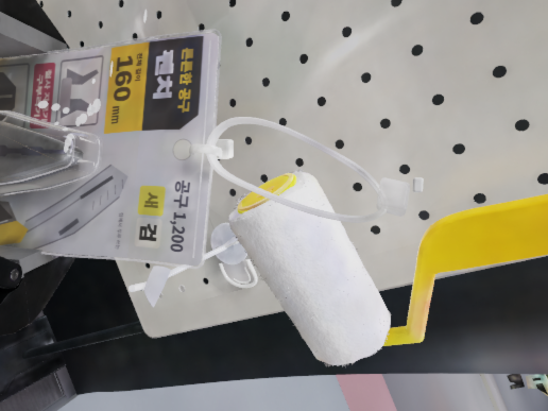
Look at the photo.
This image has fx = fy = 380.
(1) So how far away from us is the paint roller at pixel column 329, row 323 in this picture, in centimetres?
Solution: It's roughly 15.7 centimetres from the lens.
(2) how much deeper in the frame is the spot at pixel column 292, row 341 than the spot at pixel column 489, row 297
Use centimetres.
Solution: Estimated 8.1 centimetres.
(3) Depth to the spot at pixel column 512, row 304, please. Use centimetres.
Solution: Approximately 26.7 centimetres.
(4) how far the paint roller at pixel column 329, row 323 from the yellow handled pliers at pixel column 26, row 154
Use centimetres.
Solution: Somewhere around 12.6 centimetres.
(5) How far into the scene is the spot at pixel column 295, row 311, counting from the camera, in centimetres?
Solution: Depth: 16.0 centimetres.
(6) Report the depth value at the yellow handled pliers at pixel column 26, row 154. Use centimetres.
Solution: That's 11.2 centimetres.
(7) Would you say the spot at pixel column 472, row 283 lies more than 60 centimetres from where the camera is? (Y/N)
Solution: N
